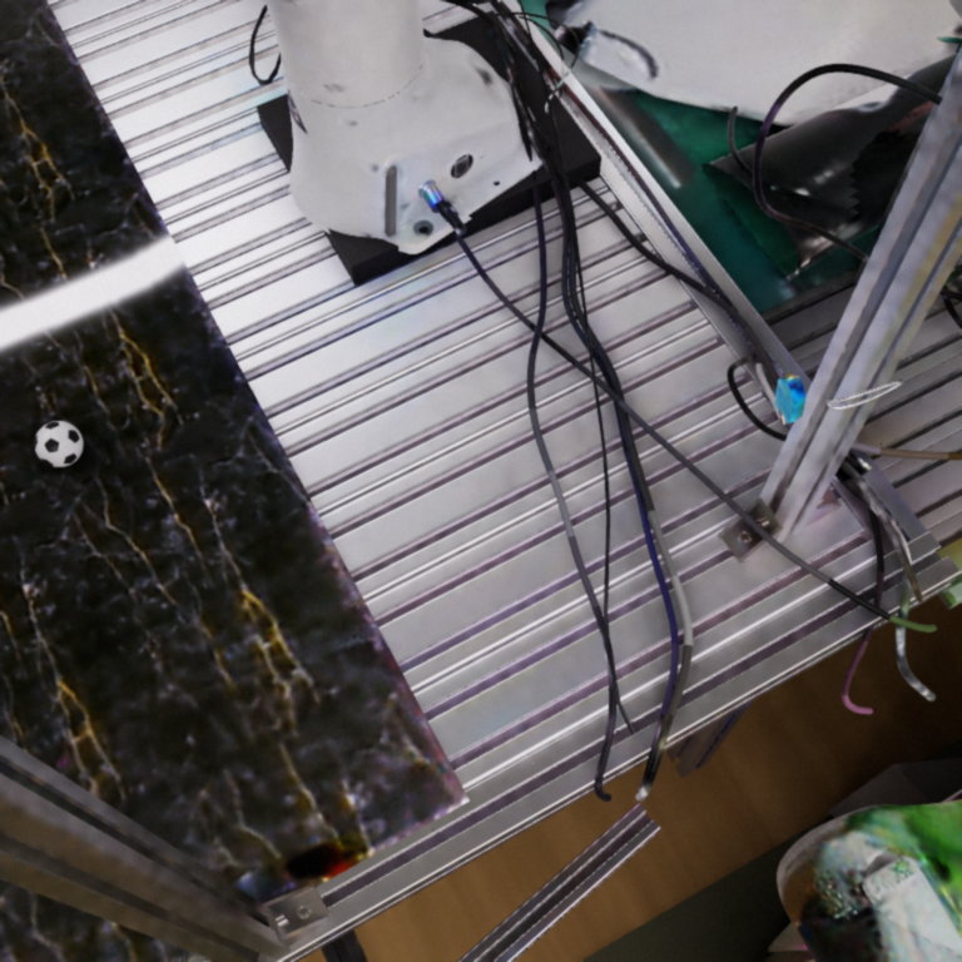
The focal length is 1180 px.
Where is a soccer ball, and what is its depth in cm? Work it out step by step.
Location: (67, 449)
Opposite edges: (34, 444), (83, 444)
Apparent size = 83 - 34 = 49 px
Physical size ≈ 3.6 cm
Depth = focal length * physical size / apparent size = 1180 * 3.6 / 49 = 86.7 cm
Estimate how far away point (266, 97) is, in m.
1.09
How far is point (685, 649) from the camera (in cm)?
83.7
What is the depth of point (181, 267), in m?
1.01
